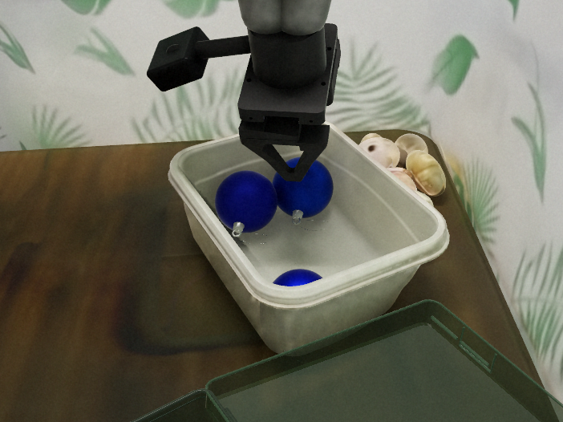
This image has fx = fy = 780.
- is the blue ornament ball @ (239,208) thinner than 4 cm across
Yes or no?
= no
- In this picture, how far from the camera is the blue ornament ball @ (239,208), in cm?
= 66.6
